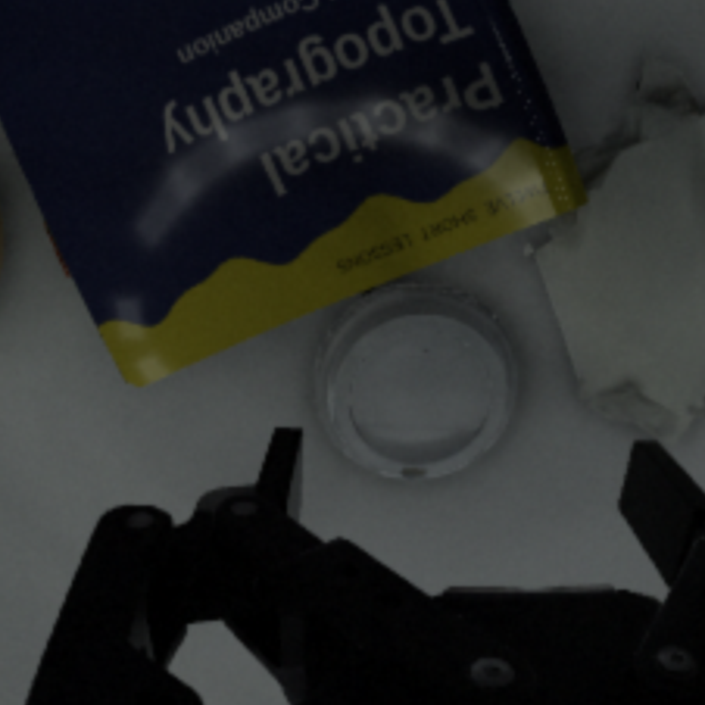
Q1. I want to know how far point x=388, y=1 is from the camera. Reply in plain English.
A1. The camera depth at point x=388, y=1 is 194 mm.

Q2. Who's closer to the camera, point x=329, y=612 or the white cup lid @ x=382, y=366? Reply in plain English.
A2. Measured from the camera, the closer of point x=329, y=612 and the white cup lid @ x=382, y=366 is point x=329, y=612.

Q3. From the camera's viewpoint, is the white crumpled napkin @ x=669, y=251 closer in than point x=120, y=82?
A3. Nope.

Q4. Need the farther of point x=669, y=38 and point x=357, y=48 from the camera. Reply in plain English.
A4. Of point x=669, y=38 and point x=357, y=48, the one farther from the camera is point x=669, y=38.

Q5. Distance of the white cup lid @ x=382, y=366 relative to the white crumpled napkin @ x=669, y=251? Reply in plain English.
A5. From the white crumpled napkin @ x=669, y=251 to the white cup lid @ x=382, y=366 it is 133 mm.

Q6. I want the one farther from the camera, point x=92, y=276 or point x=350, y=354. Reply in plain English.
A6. Seen from the camera, of point x=92, y=276 and point x=350, y=354 the further one is point x=350, y=354.

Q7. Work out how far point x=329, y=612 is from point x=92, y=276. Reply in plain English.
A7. The vector from point x=329, y=612 to point x=92, y=276 has a length of 180 mm.

